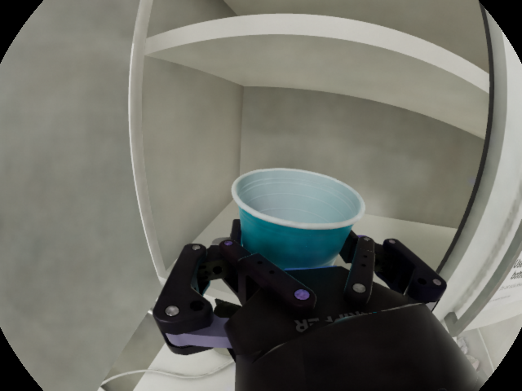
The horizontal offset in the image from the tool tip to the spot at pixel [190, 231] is 128mm to the left.
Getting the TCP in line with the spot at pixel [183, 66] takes 115mm to the left and 170mm up.
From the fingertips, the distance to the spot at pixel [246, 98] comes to 352mm.
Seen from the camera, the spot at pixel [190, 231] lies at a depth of 302mm.
